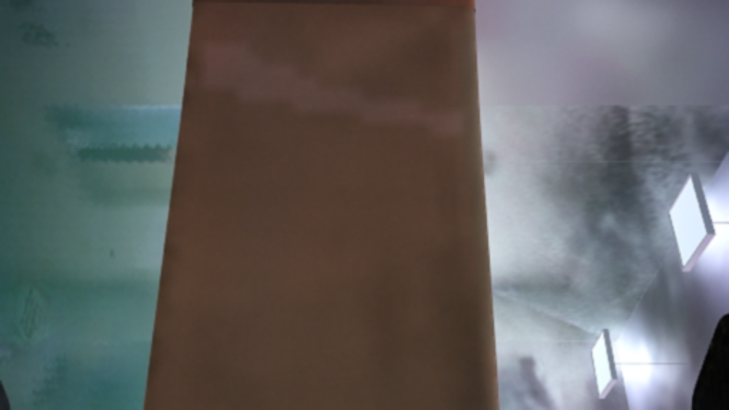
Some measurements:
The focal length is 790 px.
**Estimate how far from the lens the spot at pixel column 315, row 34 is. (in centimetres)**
13.3 cm

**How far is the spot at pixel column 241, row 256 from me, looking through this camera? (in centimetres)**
11.8 cm

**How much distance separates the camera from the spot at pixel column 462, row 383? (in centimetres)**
11.1 cm

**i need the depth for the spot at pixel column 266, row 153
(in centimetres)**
12.5 cm

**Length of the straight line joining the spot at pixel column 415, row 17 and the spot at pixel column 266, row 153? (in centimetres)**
3.5 cm

